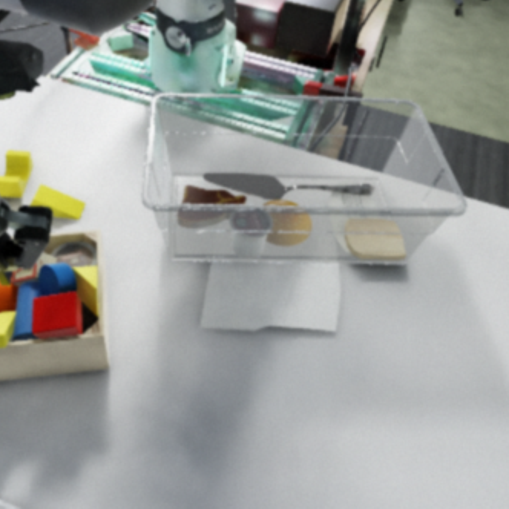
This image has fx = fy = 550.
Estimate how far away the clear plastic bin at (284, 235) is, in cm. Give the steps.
Real size ≈ 34.0 cm
Edges: (142, 176), (456, 183)
Size in pixels = √((456 - 142)² + (183 - 176)²) = 314 px
Depth = focal length × real size / size in pixels = 550 × 34.0 / 314 = 59.6 cm
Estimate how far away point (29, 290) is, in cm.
52.8
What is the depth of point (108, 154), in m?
0.767
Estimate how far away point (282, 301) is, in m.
0.606
